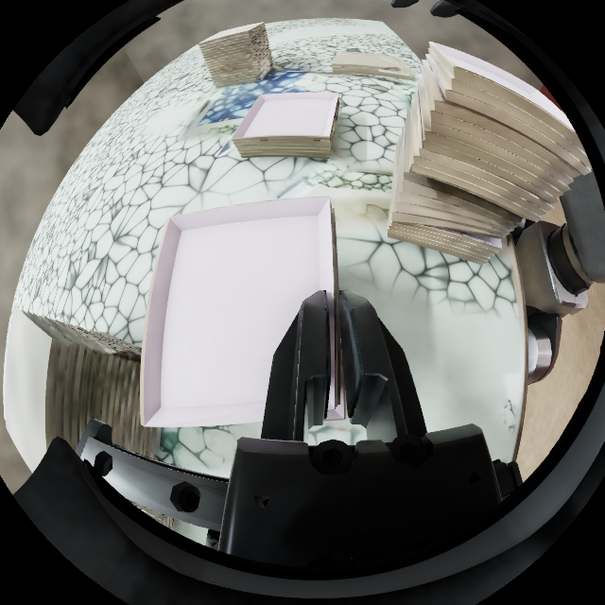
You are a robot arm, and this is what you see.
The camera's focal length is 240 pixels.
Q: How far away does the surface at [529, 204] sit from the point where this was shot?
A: 9.0 cm from the camera.
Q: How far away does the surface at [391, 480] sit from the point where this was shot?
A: 2.1 cm from the camera.
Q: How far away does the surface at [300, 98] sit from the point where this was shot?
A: 22.5 cm from the camera.
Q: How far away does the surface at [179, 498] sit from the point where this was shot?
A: 2.8 cm from the camera.
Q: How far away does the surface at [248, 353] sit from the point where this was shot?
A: 10.6 cm from the camera.
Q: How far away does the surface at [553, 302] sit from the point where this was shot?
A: 18.4 cm from the camera.
